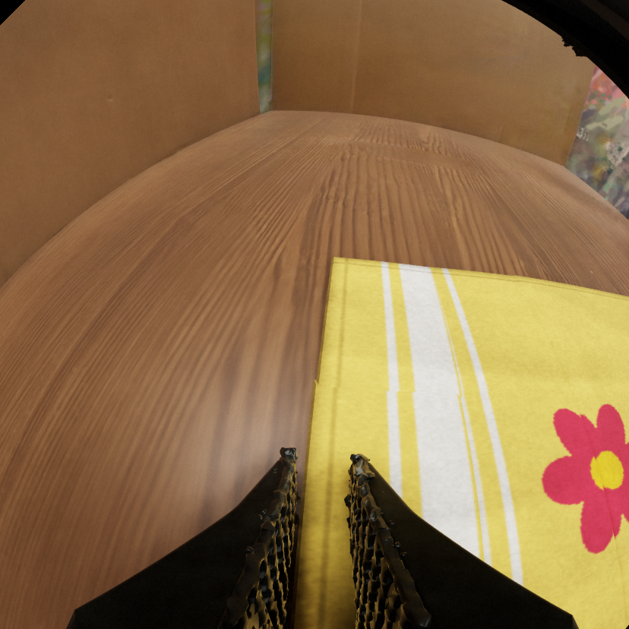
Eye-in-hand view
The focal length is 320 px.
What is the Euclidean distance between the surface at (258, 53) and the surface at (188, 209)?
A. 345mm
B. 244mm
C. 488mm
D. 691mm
D

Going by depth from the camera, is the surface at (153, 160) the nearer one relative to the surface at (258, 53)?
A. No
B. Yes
B

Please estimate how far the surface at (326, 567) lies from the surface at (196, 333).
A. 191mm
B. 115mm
B

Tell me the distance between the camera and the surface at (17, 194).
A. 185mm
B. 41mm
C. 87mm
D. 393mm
A

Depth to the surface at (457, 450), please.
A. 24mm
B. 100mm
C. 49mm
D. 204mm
B

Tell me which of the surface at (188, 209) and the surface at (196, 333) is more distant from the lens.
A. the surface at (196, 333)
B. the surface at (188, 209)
B

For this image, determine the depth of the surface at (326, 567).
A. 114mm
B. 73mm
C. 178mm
B

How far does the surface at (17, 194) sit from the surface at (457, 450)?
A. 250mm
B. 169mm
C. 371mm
C

